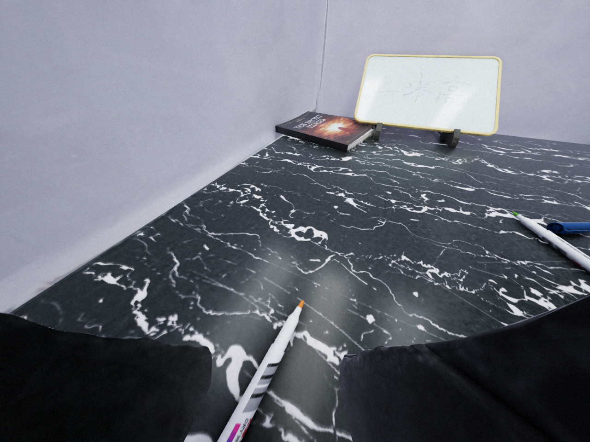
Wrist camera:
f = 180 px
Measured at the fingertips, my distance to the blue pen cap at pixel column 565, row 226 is 33.4 cm.
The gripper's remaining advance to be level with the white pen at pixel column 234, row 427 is 1.9 cm.
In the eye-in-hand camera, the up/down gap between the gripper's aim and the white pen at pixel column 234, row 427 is 5.9 cm down.
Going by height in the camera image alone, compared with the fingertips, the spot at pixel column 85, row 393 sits lower.
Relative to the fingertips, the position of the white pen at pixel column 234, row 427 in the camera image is lower.
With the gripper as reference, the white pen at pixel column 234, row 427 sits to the left.
